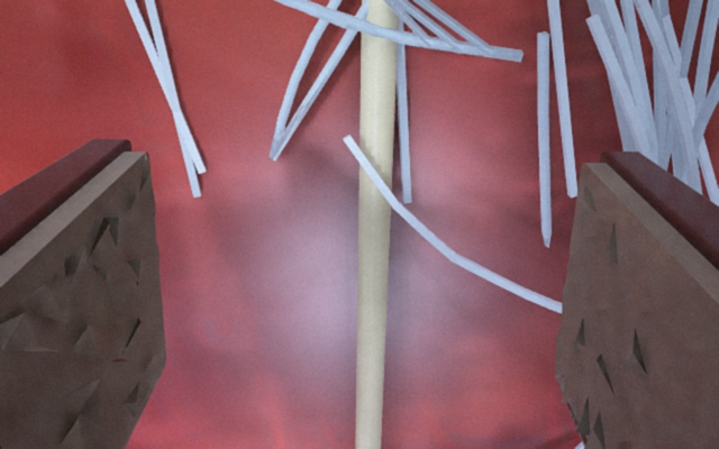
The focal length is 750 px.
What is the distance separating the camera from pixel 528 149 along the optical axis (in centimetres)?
11.3

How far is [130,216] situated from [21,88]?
60 millimetres

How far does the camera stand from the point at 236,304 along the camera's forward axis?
0.131 m

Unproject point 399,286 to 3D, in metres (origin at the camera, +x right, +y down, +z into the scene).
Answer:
(0.007, 0.011, 0.128)

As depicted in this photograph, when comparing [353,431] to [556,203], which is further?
[353,431]

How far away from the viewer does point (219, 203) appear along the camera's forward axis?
12.0cm

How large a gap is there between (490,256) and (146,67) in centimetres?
6.1

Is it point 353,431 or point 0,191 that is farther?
point 353,431

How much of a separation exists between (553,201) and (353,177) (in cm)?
3.2

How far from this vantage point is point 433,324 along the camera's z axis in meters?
0.132

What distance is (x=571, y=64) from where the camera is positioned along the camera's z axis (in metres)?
0.105

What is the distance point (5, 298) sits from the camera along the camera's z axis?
4.1cm

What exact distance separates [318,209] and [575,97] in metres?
0.043

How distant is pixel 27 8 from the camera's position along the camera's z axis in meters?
0.103

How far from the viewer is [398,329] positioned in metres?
0.133

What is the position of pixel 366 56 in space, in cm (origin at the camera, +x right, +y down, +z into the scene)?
(0.1, -2.3, 10.1)
